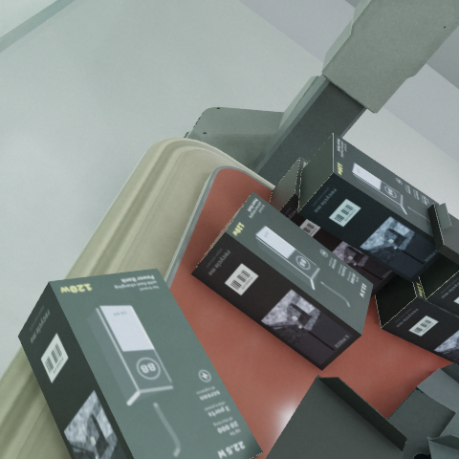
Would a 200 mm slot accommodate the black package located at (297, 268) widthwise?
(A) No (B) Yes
(B) Yes
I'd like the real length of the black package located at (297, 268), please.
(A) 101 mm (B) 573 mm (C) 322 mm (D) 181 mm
(D) 181 mm
